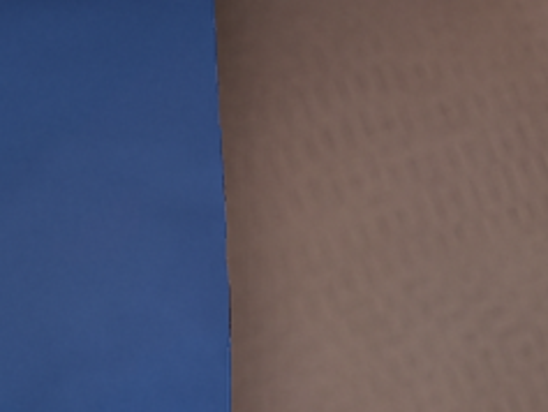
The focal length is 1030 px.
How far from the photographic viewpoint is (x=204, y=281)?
10.5cm

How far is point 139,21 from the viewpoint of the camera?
0.108m

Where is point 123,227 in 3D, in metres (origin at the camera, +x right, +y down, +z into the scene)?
(-0.015, 0.002, 0.102)

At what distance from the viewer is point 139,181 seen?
0.104 metres

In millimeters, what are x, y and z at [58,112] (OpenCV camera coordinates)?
(-21, -9, 101)

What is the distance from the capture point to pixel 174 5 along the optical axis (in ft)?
0.361

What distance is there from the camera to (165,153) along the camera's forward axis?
0.348 feet

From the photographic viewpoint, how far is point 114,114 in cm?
10.4

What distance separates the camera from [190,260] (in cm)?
10.5

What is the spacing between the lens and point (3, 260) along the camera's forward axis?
0.095 meters

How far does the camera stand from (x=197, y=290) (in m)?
0.105

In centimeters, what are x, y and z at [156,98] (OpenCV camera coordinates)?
(-1.2, -1.1, 10.7)
